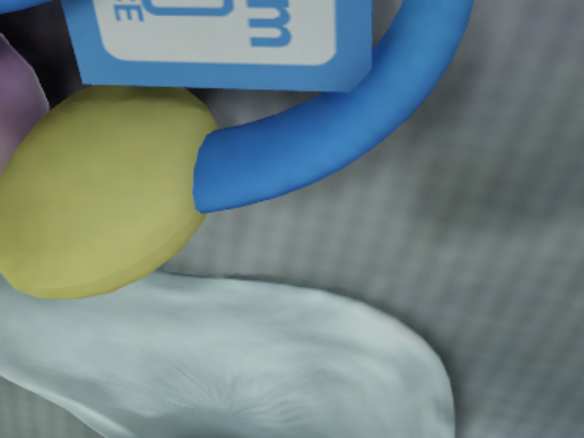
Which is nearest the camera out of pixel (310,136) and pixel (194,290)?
Pixel (310,136)
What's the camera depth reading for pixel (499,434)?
About 22.6 centimeters
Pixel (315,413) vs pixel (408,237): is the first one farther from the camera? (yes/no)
Yes
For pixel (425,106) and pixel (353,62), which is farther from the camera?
Pixel (425,106)
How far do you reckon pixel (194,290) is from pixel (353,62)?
About 9.3 centimeters
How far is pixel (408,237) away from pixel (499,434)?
About 7.1 centimeters
